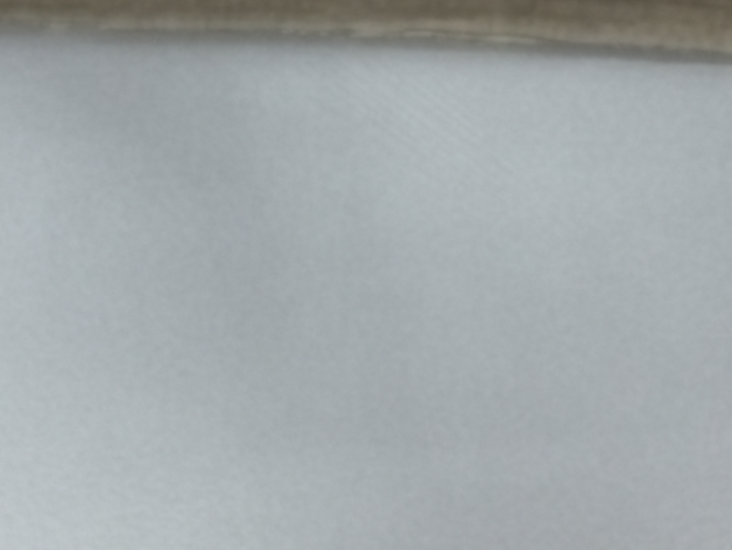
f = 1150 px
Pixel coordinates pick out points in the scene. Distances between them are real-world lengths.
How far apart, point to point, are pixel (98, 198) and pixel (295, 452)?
About 82 mm apart.

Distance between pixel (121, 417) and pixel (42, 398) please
Close to 21 mm.

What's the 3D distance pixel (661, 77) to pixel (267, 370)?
My estimate is 120 mm.

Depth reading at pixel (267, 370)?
295 mm or so.

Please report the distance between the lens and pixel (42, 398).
Roughly 295 mm from the viewpoint.

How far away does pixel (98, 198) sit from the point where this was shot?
I'd estimate 281 mm.

